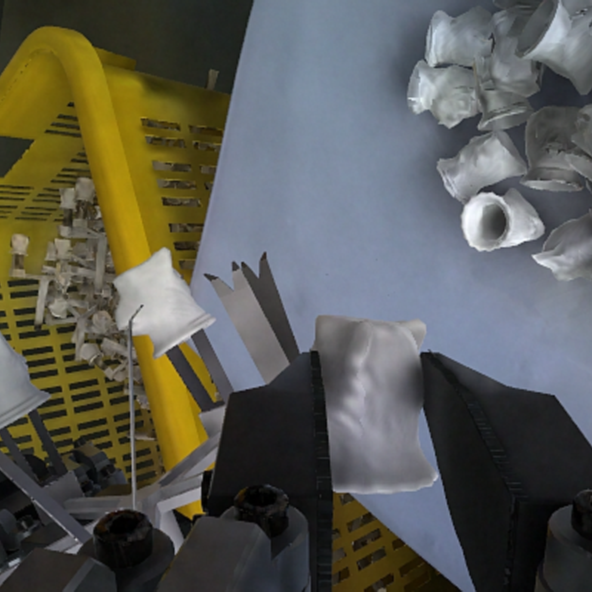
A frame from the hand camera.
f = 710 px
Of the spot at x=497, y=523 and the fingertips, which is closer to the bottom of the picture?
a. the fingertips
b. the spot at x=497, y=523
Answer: b
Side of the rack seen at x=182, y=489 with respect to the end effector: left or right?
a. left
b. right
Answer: a
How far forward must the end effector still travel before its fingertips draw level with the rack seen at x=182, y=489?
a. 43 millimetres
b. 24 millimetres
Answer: a
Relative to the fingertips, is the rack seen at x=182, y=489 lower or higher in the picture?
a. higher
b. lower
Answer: b
